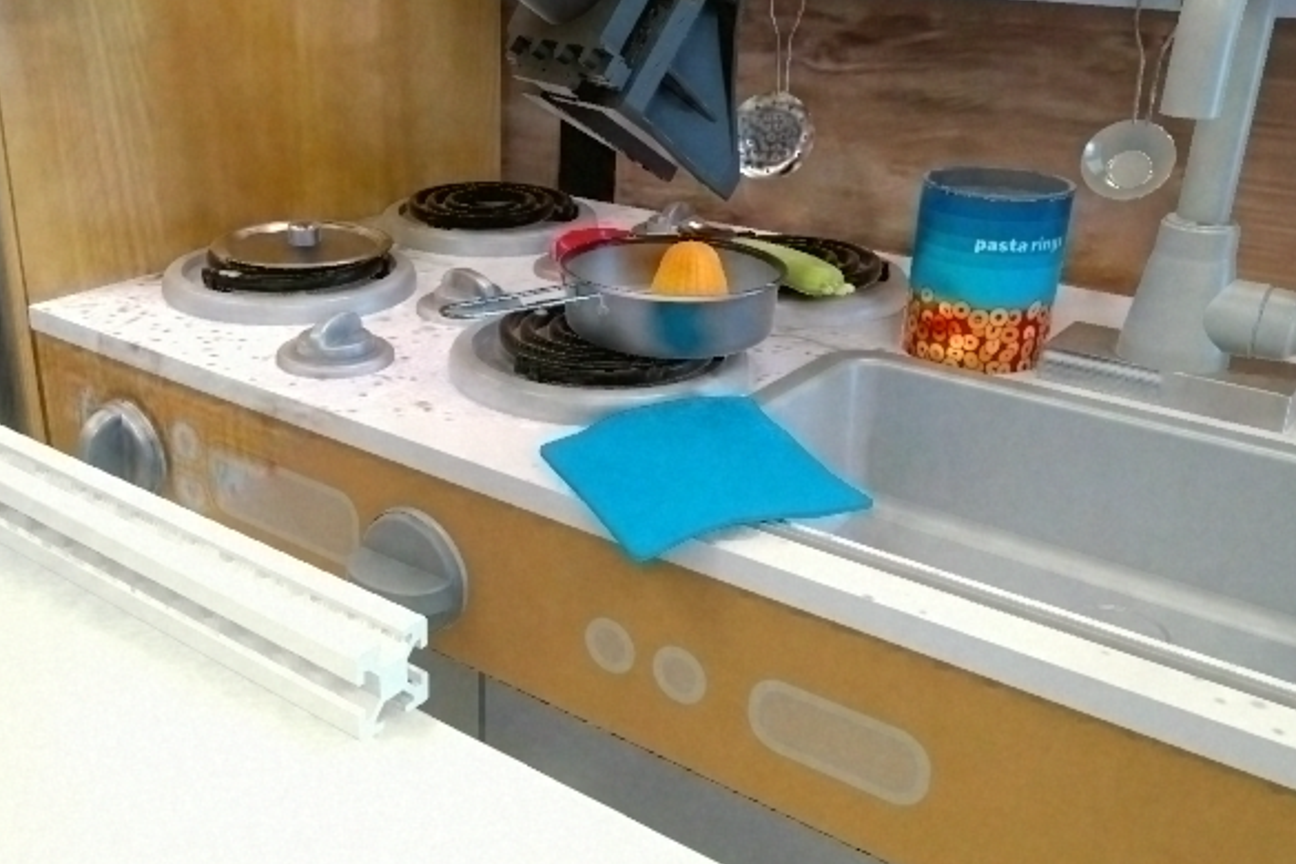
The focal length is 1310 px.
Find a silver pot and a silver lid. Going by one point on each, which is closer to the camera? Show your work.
Silver pot: at (685, 326), depth ≈ 53.3 cm
Silver lid: at (291, 244), depth ≈ 69.6 cm
Compare the depths: 53.3 < 69.6
Closer: silver pot
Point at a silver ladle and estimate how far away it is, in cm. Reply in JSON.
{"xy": [1142, 151], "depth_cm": 63.8}
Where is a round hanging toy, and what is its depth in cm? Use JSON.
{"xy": [794, 118], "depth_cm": 74.3}
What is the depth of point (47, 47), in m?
0.646
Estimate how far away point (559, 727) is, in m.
0.515
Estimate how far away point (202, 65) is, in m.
0.719
